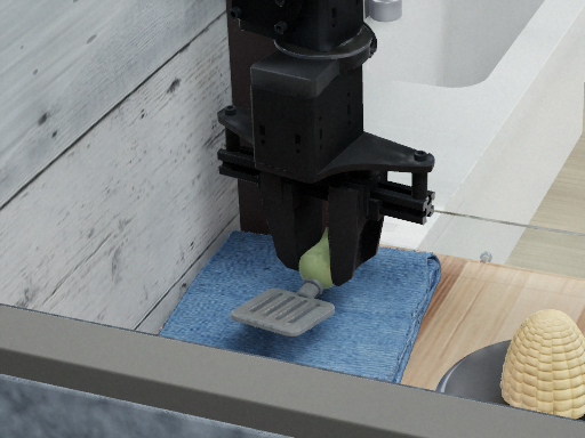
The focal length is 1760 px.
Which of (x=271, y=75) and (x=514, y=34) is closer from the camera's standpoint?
(x=271, y=75)

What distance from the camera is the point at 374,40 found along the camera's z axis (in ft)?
2.468

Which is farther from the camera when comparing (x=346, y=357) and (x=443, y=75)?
(x=443, y=75)

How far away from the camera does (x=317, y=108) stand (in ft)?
2.269

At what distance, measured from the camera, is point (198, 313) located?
0.778 meters

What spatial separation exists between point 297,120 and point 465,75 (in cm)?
49.2

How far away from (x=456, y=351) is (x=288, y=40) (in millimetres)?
155

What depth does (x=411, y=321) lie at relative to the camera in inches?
30.29

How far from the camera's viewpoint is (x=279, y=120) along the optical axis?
0.698 m

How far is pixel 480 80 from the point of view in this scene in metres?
1.167

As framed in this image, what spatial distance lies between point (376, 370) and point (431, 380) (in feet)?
0.080

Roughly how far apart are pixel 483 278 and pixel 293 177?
14.0cm

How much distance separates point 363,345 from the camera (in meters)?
0.750

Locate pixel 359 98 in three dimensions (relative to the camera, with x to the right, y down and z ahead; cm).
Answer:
(2.7, -5.0, 72.4)

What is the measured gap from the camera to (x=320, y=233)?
77.2 centimetres

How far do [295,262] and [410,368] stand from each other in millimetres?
68

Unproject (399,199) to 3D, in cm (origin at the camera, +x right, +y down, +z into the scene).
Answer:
(4.4, -0.8, 72.3)

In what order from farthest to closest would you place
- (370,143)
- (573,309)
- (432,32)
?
(432,32), (573,309), (370,143)

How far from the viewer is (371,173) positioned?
0.728 metres

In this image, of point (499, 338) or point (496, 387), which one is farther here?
point (499, 338)

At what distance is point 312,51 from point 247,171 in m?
0.080

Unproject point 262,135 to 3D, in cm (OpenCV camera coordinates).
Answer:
(-1.2, -3.4, 70.6)

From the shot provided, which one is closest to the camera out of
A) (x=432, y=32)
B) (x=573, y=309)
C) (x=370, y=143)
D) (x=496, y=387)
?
(x=496, y=387)
